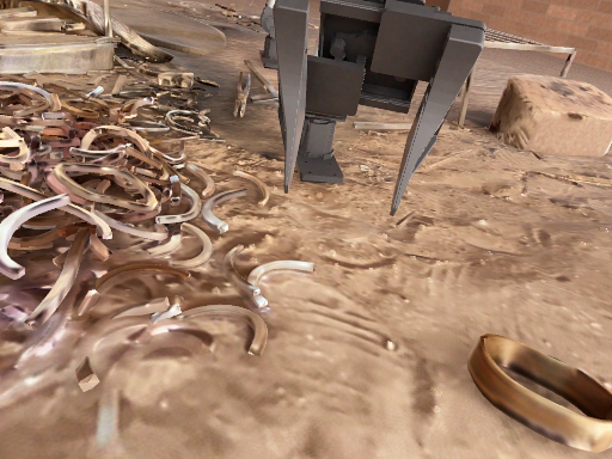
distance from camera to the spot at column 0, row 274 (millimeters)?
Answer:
I'd estimate 393 millimeters.
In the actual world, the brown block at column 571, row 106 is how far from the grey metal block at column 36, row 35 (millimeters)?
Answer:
I get 1195 millimeters.
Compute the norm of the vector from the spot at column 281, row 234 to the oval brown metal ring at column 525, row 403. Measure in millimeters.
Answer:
I'd say 313 millimeters.
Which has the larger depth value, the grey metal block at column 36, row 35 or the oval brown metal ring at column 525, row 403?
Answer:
The grey metal block sits farther back.
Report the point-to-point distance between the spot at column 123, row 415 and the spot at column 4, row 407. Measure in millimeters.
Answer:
71 millimeters
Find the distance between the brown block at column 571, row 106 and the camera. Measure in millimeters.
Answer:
Roughly 1055 millimeters.
